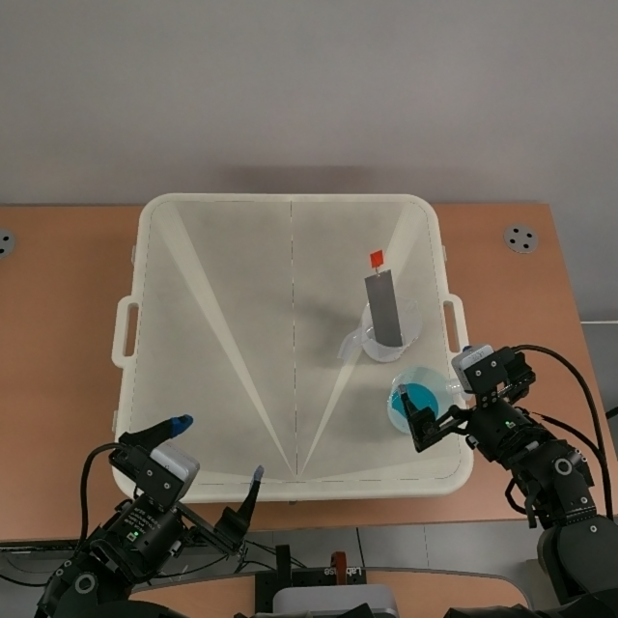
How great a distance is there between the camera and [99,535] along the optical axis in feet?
1.80

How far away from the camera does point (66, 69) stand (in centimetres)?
100.4

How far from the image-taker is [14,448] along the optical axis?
1084mm

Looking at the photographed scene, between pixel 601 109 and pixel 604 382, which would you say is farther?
pixel 604 382

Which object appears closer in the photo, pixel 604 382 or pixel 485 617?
pixel 485 617

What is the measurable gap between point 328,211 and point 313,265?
0.382ft

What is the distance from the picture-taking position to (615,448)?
6.266ft

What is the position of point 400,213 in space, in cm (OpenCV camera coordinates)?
(16.8, -17.5, 108.0)

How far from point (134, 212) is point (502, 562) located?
1.44 metres

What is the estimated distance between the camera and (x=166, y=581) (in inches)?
65.94

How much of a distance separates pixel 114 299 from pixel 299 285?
449 mm

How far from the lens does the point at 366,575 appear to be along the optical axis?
100.7cm

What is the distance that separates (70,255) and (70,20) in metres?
0.50

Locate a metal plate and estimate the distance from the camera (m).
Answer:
(378, 296), 0.898 m

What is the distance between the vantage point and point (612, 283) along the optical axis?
1.84 m

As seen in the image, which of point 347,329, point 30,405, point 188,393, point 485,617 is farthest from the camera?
point 30,405

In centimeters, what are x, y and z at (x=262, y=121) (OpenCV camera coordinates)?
(-9.1, -36.4, 113.6)

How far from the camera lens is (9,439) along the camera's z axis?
42.94 inches
